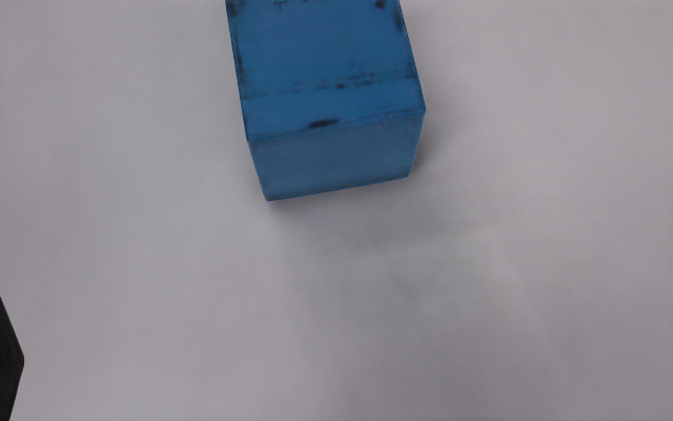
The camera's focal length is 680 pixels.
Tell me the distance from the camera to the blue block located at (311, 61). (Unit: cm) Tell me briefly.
Close to 19.1 centimetres.

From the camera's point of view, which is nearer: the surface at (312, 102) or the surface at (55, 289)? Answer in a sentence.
That's the surface at (312, 102).

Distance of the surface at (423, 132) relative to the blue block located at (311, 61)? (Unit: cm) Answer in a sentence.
That's roughly 6.2 centimetres.

